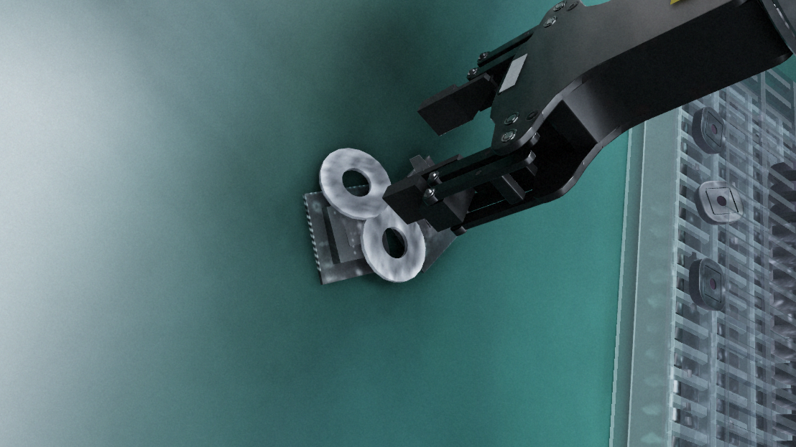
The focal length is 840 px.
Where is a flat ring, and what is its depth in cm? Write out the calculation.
Location: (346, 207)
Edges: (324, 159), (385, 208)
Size in the image = sqrt((385 - 324)**2 + (208 - 159)**2) = 78 px
Physical size ~ 3.4 cm
Distance from the camera = focal length * physical size / size in the image = 840 * 3.4 / 78 = 36.6 cm
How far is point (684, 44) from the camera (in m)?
0.24
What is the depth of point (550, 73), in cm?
27.9
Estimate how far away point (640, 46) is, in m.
0.25
